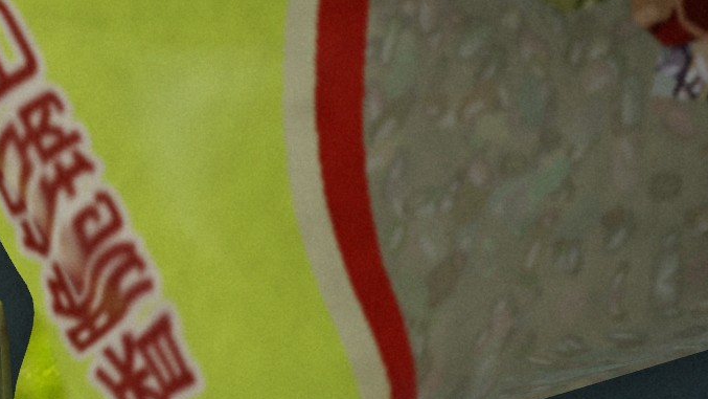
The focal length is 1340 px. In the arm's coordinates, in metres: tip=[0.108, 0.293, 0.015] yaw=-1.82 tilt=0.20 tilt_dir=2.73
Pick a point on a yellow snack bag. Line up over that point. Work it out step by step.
Yellow snack bag: at (345, 120)
Going straight down, the gripper lands at: (480, 9)
Error right in the image ≈ -0.020 m
Error up in the image ≈ -0.018 m
Image right, in the arm's axes = (cos(yaw), sin(yaw)) = (cos(-1.82), sin(-1.82)) = (-0.247, -0.969)
Image up, in the arm's axes = (-sin(yaw), cos(yaw)) = (0.969, -0.247)
Move = error right × image right + error up × image up = -0.020 × (-0.247, -0.969) + (-0.018) × (0.969, -0.247) = (-0.013, 0.024) m
Goal = tip + move = (0.108, 0.293) + (-0.013, 0.024) = (0.095, 0.317) m
Length of the move = √((-0.013)² + 0.024²) = 0.027 m
Lined up to begin with (within 0.02 m)? 0.027 ≥ 0.02, so no
